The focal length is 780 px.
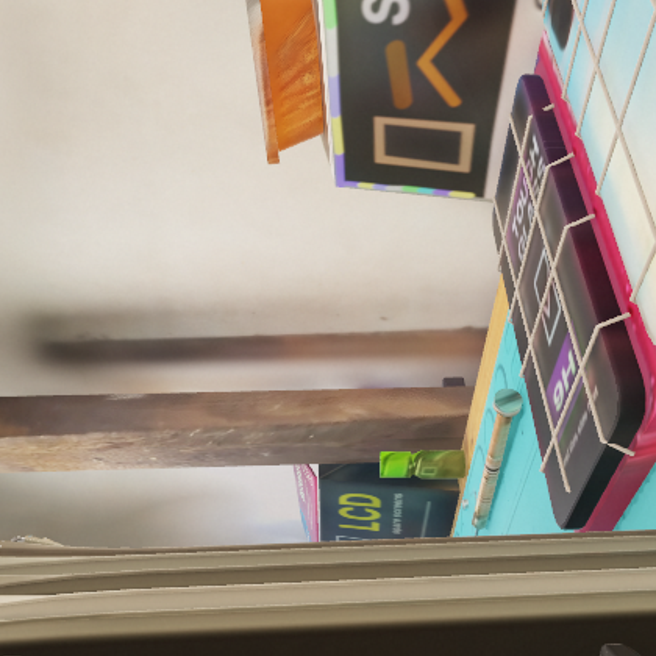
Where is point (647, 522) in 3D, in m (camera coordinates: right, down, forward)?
(0.098, 0.060, 0.232)

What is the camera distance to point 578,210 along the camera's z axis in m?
0.260

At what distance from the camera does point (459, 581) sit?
0.123 meters

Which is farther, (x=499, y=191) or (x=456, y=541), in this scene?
(x=499, y=191)

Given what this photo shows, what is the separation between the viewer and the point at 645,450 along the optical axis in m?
0.221

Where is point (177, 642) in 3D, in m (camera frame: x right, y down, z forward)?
(-0.021, 0.045, 0.110)

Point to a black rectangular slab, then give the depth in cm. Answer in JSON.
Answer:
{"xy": [539, 206], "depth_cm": 28.9}

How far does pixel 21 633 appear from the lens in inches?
4.38

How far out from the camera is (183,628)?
0.364 ft

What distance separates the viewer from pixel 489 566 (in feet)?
0.435

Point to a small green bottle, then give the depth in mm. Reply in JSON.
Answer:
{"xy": [406, 467], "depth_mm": 538}

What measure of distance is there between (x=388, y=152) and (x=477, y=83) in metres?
0.054

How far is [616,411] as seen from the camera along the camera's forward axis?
0.214m

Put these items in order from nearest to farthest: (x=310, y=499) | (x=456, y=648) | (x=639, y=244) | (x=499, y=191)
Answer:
(x=456, y=648) < (x=639, y=244) < (x=499, y=191) < (x=310, y=499)

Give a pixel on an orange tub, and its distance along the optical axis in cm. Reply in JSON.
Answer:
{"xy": [294, 122], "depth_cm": 38.3}

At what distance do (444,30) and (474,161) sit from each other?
6.5 cm

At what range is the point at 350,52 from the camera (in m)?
0.335

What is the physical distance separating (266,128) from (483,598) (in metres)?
0.301

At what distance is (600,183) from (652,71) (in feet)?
0.134

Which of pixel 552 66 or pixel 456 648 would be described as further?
pixel 552 66
